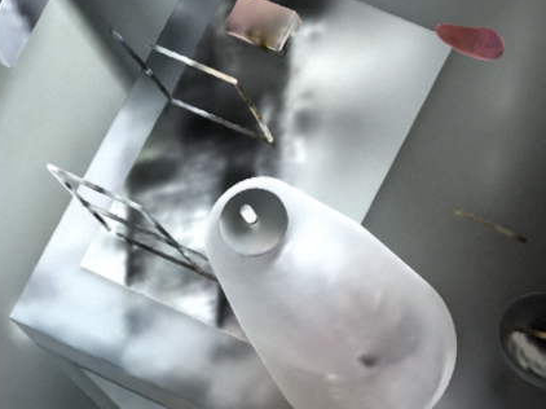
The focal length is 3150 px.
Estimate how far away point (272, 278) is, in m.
1.598
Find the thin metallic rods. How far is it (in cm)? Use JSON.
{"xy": [152, 219], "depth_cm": 172.0}
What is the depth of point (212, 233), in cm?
160.4
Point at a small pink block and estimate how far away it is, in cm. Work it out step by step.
Pixel: (268, 27)
Endpoints: (231, 11), (294, 37)
Apparent span = √((294 - 231)² + (37 - 11)²) = 68 px
True span ≈ 4.0 cm
Depth = focal length · true span / apparent span = 3150 · 4.0 / 68 = 185.3 cm
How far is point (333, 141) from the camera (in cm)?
180.9
